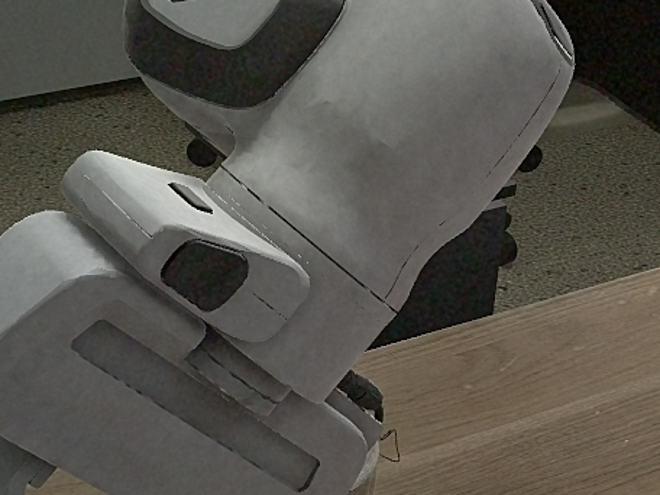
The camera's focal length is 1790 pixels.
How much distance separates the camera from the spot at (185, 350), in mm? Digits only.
650

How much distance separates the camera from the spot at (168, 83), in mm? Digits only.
702

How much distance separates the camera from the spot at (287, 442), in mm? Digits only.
712

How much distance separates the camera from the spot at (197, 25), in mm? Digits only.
683

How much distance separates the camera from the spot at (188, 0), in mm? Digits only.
691

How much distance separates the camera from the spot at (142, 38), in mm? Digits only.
705

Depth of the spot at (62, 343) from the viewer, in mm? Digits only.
626

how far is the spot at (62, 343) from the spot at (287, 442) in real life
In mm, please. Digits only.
123

